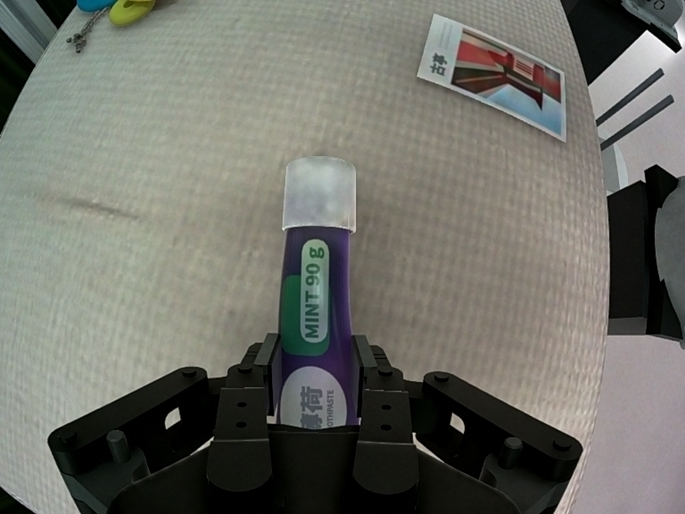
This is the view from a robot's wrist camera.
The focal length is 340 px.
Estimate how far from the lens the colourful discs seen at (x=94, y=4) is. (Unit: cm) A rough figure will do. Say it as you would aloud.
Twenty-four centimetres
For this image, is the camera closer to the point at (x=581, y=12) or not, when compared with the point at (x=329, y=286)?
No
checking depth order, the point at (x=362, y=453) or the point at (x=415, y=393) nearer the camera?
The point at (x=362, y=453)
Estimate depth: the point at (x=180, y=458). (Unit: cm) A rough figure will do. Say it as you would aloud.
Nine centimetres
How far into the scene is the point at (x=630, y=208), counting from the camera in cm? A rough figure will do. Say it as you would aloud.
Twenty-seven centimetres
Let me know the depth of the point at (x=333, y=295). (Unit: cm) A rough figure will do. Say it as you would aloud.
Fourteen centimetres
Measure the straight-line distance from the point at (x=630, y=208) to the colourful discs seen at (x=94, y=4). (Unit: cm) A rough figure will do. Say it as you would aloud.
Sixty-two centimetres
